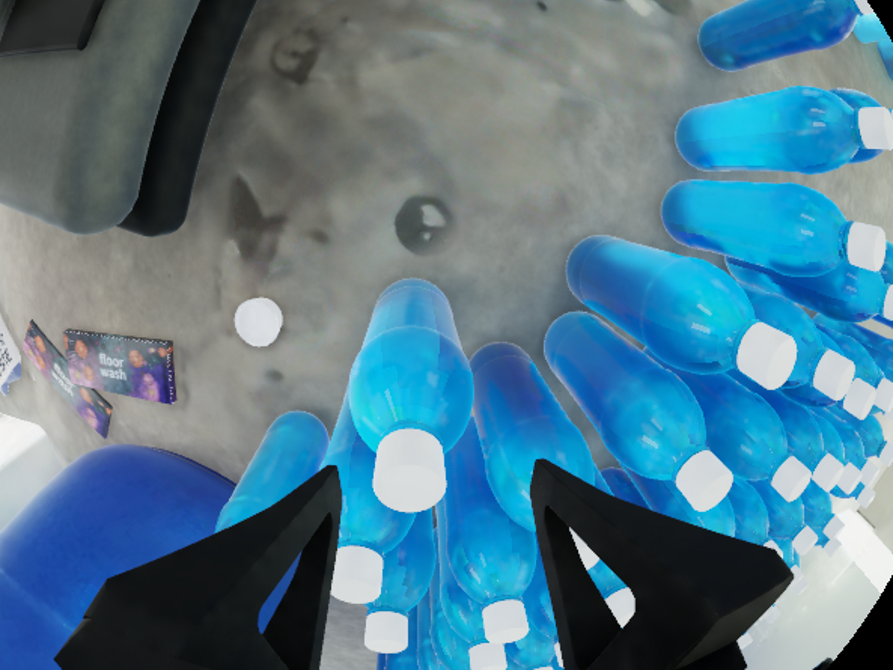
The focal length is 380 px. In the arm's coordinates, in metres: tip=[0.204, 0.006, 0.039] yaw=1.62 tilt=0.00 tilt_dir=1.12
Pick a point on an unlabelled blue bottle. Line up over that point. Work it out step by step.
Unlabelled blue bottle: pixel (408, 377)
Spot straight below the gripper: (427, 350)
Error right in the picture ~ -0.010 m
Error up in the picture ~ -0.006 m
Picture right, in the arm's axes = (cos(yaw), sin(yaw)) = (cos(1.62), sin(1.62)) = (-0.049, 0.999)
Picture up, in the arm's axes = (-sin(yaw), cos(yaw)) = (-0.999, -0.049)
Move = error right * picture right + error up * picture up = -0.010 * (-0.049, 0.999) + (-0.006) * (-0.999, -0.049) = (0.006, -0.010) m
Goal = tip + move = (0.204, 0.006) + (0.006, -0.010) = (0.210, -0.004) m
Length of the move = sqrt(0.006**2 + (-0.010)**2) = 0.012 m
Lined up to begin with (within 0.02 m)? 0.012 < 0.02, so yes
